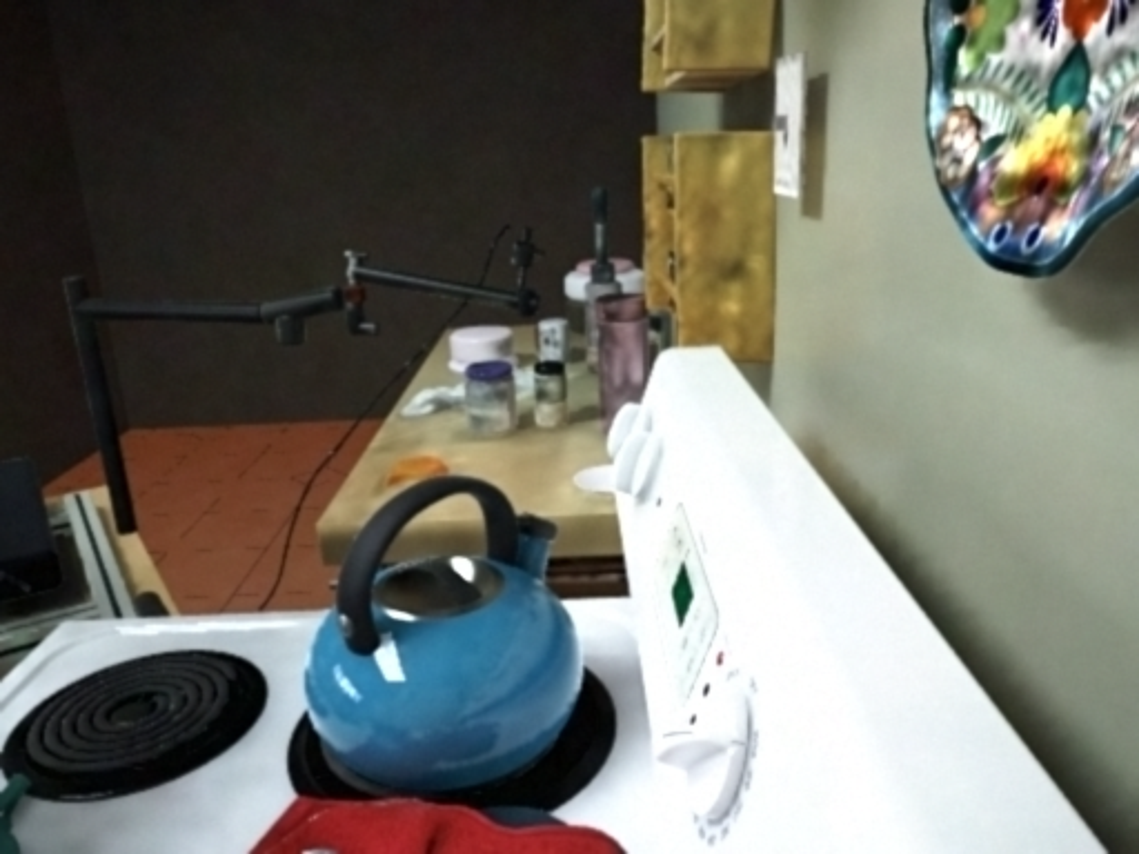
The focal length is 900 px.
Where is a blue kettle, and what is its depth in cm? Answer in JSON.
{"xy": [390, 710], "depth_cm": 57.8}
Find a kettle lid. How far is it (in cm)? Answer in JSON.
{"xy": [450, 586], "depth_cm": 63.1}
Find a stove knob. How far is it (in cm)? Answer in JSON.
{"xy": [706, 768], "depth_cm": 35.5}
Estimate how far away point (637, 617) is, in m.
0.589
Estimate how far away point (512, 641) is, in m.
0.608
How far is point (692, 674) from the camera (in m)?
0.438
